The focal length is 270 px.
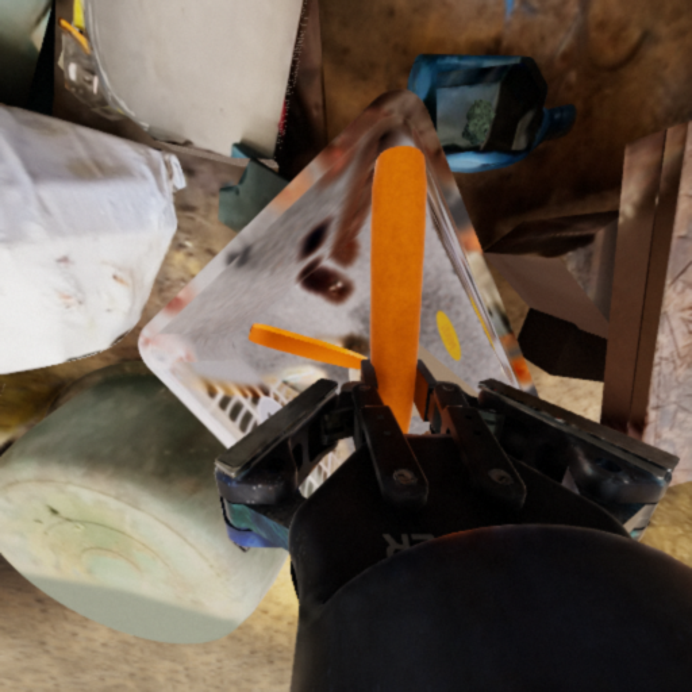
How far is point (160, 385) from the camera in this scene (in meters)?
0.459

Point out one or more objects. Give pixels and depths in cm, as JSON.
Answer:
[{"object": "blue container", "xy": [452, 81], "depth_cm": 32.5}]

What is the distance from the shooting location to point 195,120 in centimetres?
32.7

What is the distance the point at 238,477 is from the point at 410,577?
2.17 inches

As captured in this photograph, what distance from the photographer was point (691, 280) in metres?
0.214

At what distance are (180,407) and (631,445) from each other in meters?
0.506

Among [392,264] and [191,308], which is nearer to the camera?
[392,264]

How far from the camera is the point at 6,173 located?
0.745 ft

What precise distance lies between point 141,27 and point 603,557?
530 millimetres

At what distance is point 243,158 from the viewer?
1.121 feet

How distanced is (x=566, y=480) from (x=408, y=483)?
6.2 centimetres

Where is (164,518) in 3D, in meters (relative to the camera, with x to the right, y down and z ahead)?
(-0.241, 0.229, 0.355)

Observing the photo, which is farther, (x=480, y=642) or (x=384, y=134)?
(x=384, y=134)

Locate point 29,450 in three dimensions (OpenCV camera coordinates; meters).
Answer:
(-0.436, 0.144, 0.367)

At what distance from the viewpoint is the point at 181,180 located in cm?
35.2

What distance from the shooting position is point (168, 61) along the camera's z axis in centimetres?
30.7

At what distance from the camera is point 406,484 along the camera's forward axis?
2.65 inches

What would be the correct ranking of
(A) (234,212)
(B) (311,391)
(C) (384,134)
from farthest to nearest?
(A) (234,212)
(C) (384,134)
(B) (311,391)
